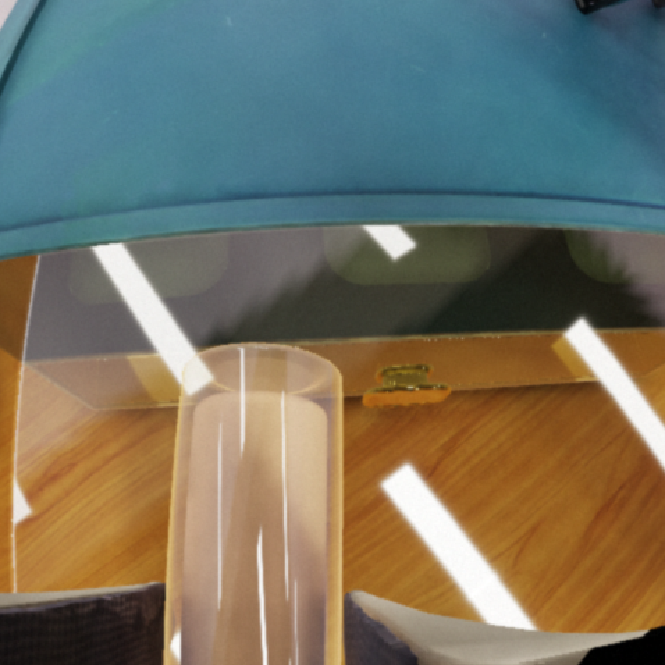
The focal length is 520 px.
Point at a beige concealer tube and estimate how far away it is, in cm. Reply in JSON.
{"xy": [221, 576], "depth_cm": 7.4}
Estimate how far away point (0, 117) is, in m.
0.137
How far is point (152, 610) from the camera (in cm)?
8.0
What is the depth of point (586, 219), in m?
0.123
